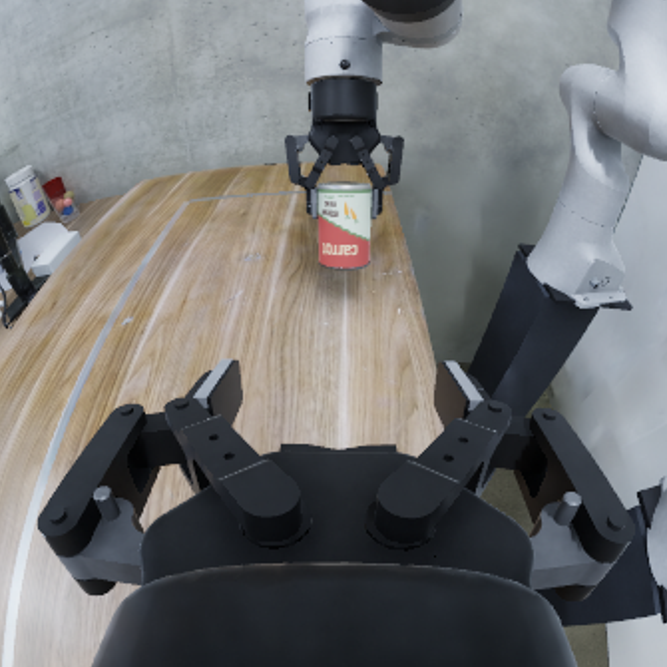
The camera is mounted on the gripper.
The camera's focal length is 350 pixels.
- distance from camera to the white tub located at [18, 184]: 78.0 cm
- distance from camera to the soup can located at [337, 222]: 39.4 cm
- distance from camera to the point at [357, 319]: 47.3 cm
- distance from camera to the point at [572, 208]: 44.8 cm
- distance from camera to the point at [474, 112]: 78.8 cm
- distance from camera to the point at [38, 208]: 88.2 cm
